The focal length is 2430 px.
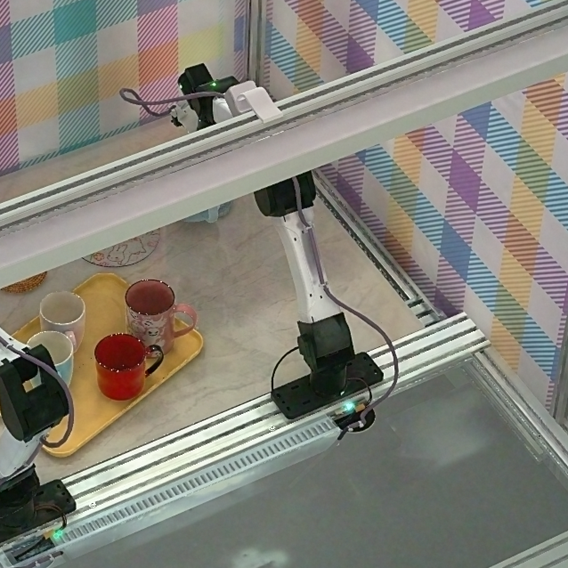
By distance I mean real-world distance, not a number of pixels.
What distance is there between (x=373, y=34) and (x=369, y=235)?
45.0 cm

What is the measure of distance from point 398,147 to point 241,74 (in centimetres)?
53.2

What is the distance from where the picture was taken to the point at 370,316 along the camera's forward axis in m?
4.443

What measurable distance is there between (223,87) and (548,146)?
645 millimetres

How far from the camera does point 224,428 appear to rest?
4246mm

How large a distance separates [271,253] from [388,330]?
0.936 ft

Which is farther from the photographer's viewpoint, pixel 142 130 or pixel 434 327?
pixel 142 130

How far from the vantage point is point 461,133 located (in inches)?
166.09

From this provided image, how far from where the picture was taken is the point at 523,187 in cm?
409.2

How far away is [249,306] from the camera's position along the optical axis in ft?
14.592

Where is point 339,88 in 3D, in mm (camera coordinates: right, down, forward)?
(78, -274, 3403)

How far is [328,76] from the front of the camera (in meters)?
4.610

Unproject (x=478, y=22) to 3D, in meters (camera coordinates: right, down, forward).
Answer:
(0.322, -0.433, 4.027)

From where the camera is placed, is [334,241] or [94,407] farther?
[334,241]

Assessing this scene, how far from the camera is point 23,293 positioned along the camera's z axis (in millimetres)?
4449

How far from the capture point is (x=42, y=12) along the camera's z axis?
4.470 meters

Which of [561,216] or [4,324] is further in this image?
[4,324]
